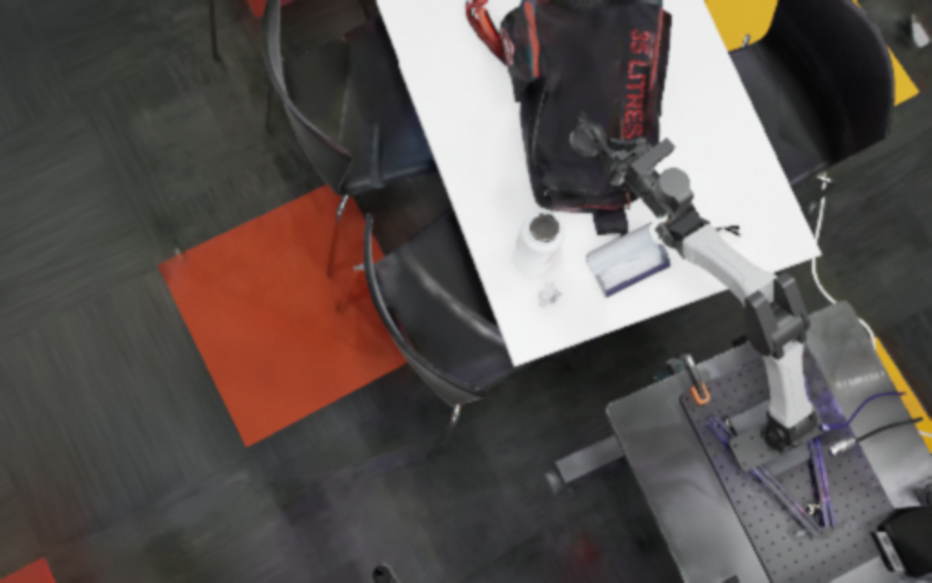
breadth of the spectacle case: 0.11 m
3D distance between the spectacle case seen at [607, 266] and the chair seen at [355, 75]: 0.87 m
est. length of the spectacle case: 0.17 m
the chair seen at [355, 75] camera depth: 2.42 m
